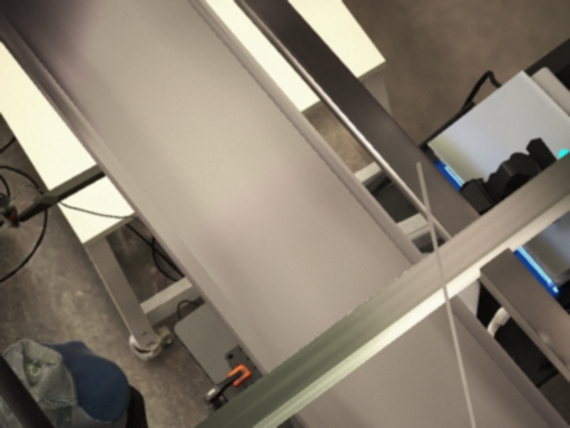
Point [552, 200] appears at a camera distance of 2.43 metres.
Point [134, 221] appears at a camera distance of 5.53 metres.
Point [472, 195] appears at a camera distance of 4.21 metres.
Point [218, 391] appears at a camera distance of 4.45 metres.
Point [149, 110] appears at a camera distance of 2.61 metres.
Point [288, 25] appears at a camera distance of 2.60 metres.
